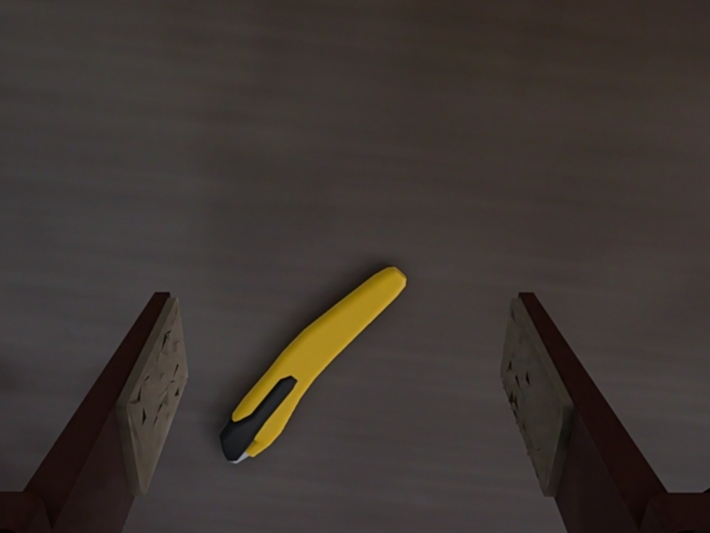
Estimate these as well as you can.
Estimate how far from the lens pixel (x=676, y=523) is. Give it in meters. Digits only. 0.079
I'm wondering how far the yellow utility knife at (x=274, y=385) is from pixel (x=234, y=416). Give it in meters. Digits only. 0.022
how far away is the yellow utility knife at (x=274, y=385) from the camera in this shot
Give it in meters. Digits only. 0.240
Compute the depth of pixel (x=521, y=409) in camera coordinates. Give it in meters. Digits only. 0.136
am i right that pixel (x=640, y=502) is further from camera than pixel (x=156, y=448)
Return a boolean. false
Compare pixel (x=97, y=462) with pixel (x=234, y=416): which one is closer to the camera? pixel (x=97, y=462)
